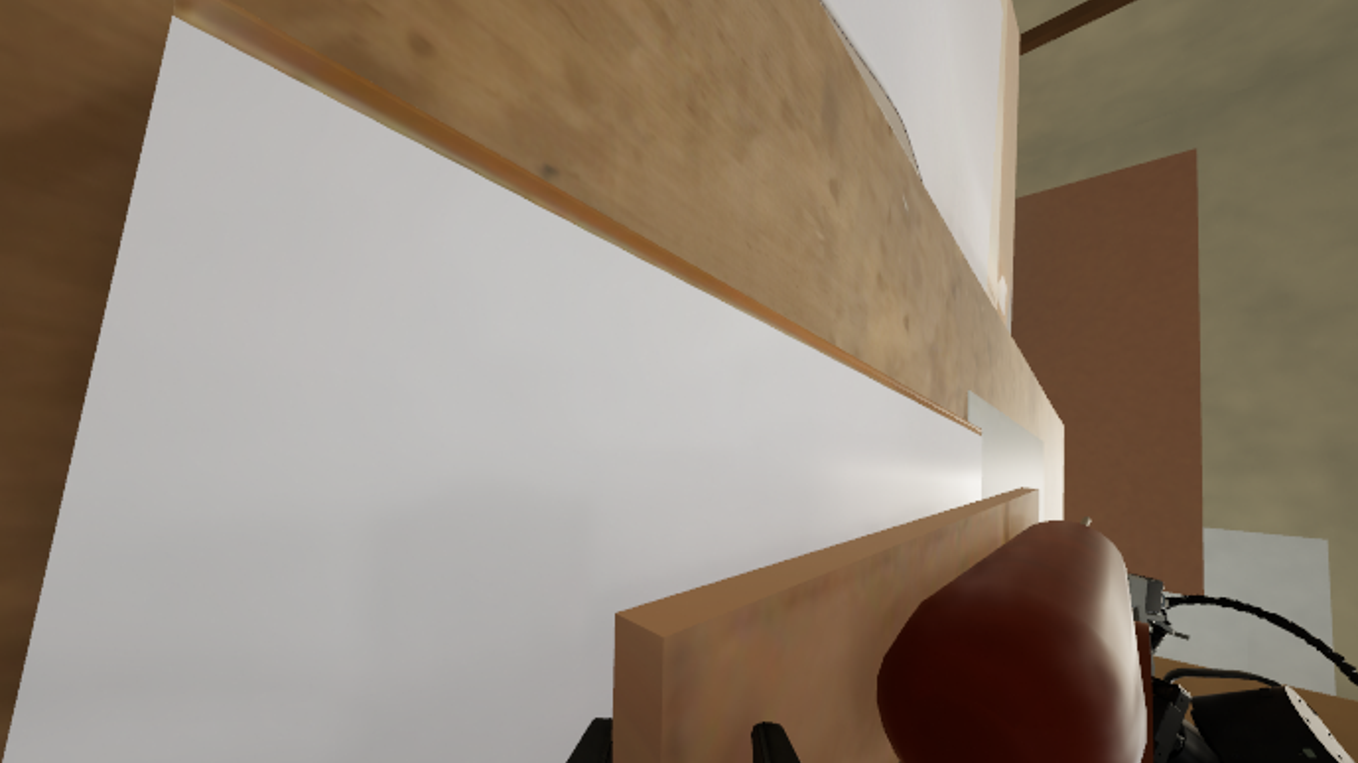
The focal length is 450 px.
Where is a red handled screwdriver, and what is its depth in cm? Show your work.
Pixel: (1014, 643)
Edges: (879, 713), (1140, 675)
Span in pixels = sqrt((1140 - 879)**2 + (713 - 675)**2) = 264 px
Actual span ~ 6.3 cm
Depth = focal length * actual span / span in pixels = 450 * 6.3 / 264 = 10.7 cm
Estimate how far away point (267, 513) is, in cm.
7.9
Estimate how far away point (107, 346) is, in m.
0.067
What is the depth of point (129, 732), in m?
0.068
